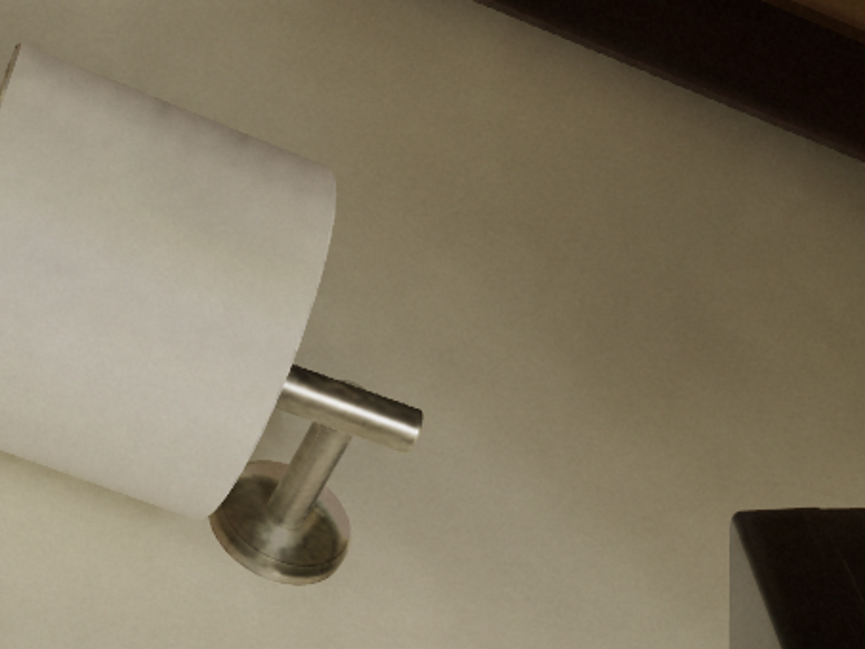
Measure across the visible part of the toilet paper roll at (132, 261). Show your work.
True size ≈ 11.5 cm
Opposite edges: (57, 471), (187, 109)
Size in the image = sqrt((187 - 57)^2 + (471 - 109)^2) = 385 px
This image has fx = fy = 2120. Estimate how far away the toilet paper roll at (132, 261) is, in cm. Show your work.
Depth = focal length * true size / size in the image = 2120 * 11.5 / 385 = 63.3 cm
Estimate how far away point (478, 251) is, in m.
0.873
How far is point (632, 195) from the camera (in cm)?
94.8
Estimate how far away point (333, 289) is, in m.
0.818
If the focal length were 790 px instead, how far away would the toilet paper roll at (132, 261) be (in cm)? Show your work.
Depth = focal length * true size / size in the image = 790 * 11.5 / 385 = 23.6 cm
